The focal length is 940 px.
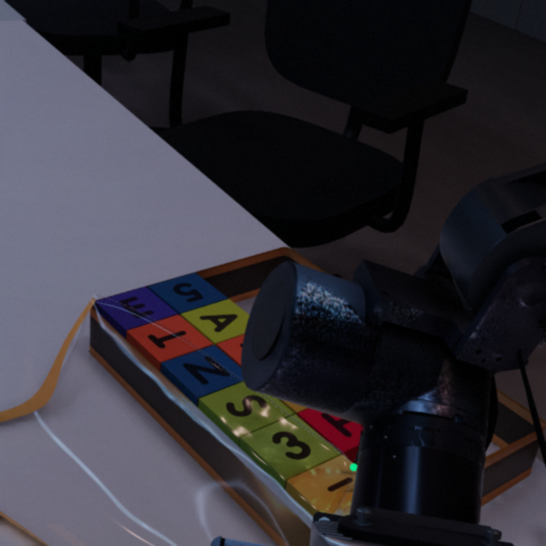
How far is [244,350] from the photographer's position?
1.441 ft

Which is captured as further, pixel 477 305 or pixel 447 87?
pixel 447 87

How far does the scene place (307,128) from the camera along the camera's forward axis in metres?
2.065

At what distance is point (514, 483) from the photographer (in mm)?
701

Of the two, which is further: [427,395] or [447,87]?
[447,87]

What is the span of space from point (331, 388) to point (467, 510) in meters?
0.078

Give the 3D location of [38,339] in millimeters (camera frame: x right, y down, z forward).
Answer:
(-201, 57, 804)

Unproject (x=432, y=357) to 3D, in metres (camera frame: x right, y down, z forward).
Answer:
(0.071, 0.037, 0.417)

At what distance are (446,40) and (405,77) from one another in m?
0.112

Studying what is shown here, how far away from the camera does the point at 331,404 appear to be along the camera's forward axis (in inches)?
16.24

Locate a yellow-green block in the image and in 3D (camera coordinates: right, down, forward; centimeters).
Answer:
[217,324], at (-4.5, 4.2, 76.0)

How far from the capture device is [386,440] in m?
0.414

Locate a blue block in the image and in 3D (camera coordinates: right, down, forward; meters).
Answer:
(180, 287), at (-0.079, 0.013, 0.804)

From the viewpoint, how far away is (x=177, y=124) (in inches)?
80.97

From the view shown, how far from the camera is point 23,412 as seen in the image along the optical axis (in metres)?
0.707

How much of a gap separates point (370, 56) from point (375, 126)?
0.418 metres

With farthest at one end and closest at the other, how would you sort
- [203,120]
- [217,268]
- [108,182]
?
[203,120], [108,182], [217,268]

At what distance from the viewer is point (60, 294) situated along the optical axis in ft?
2.857

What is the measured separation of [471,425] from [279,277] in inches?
4.23
